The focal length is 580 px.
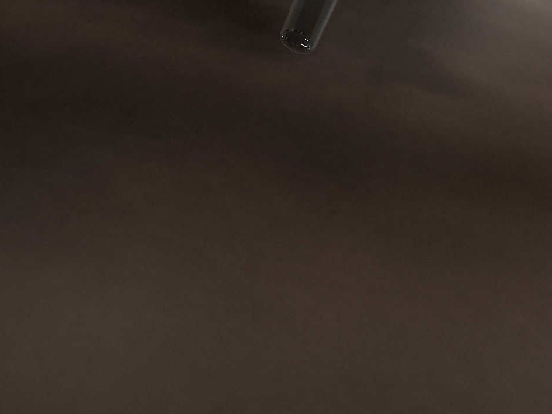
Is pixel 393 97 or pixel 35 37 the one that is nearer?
pixel 35 37

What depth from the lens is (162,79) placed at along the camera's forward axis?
32.7cm

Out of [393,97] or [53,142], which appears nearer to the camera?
[53,142]

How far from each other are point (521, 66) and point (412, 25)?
0.361ft

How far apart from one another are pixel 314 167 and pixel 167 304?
0.13 m

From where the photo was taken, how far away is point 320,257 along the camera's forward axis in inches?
10.92

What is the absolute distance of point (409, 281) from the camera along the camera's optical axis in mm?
288

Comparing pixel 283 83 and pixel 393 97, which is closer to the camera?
pixel 283 83

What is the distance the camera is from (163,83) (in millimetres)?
324

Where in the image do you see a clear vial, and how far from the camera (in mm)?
[306,13], 377 mm

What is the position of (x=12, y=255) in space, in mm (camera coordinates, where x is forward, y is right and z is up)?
(222, -101, -19)

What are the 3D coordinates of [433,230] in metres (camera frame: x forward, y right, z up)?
(0.320, 0.087, -0.013)

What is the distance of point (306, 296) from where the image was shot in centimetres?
25.8

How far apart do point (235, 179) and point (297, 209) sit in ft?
0.11

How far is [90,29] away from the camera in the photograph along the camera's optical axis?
334 mm

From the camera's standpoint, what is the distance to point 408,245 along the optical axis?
12.02 inches

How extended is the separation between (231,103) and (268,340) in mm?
152

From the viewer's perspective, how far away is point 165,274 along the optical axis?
0.24 meters
